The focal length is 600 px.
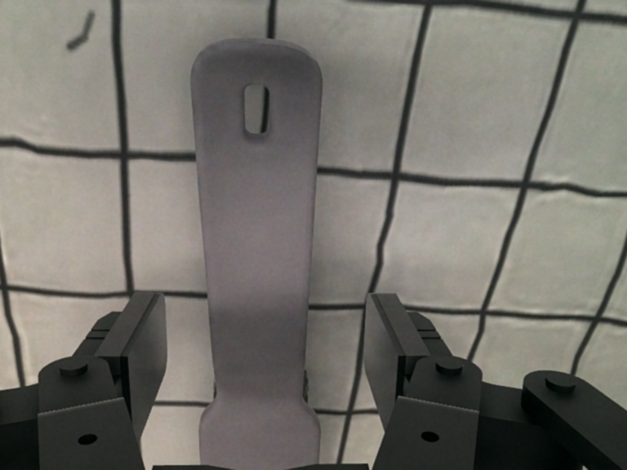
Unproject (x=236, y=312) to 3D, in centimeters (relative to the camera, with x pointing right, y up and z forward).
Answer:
(-1.8, -1.8, 14.4)

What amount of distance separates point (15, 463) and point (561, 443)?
0.298 feet

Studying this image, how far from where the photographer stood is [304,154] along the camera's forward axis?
0.397 feet

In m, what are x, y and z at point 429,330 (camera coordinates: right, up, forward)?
(0.027, -0.022, 0.141)

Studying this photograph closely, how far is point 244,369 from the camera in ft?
0.509

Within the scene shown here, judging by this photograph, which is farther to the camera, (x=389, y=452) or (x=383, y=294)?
(x=383, y=294)

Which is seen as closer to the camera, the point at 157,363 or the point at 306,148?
the point at 306,148

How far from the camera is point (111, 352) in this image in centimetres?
11.7

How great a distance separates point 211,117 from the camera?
115 millimetres

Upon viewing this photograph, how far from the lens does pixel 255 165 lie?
121 millimetres

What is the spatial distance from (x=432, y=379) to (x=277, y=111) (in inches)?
2.25

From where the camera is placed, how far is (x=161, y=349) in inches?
5.82

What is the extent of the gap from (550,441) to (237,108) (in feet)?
0.268

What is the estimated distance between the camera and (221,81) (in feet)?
0.366

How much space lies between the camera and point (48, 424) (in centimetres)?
8.3

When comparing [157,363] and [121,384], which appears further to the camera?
[157,363]

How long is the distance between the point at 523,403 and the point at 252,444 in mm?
96

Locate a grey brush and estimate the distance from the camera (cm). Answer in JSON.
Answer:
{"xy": [255, 267], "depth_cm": 13.7}
